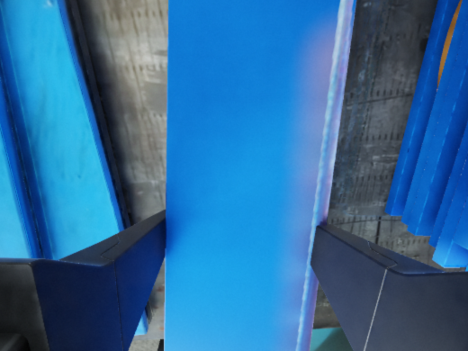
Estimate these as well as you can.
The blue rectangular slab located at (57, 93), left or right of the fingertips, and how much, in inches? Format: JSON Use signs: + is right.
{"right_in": -4.6}
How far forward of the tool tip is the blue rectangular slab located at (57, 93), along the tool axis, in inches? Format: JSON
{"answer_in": 1.8}
